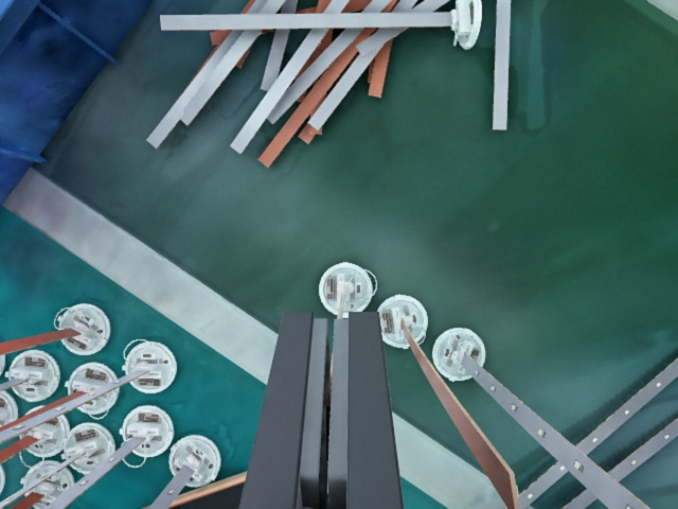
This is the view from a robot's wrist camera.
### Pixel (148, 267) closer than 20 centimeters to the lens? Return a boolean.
false

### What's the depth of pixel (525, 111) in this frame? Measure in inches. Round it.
approx. 15 inches

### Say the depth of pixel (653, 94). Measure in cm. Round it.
approx. 38 centimeters

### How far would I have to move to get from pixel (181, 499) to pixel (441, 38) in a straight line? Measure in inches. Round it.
approx. 17 inches

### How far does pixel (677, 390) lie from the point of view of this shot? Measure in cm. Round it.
approx. 38 centimeters

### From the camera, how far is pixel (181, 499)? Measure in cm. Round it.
approx. 39 centimeters

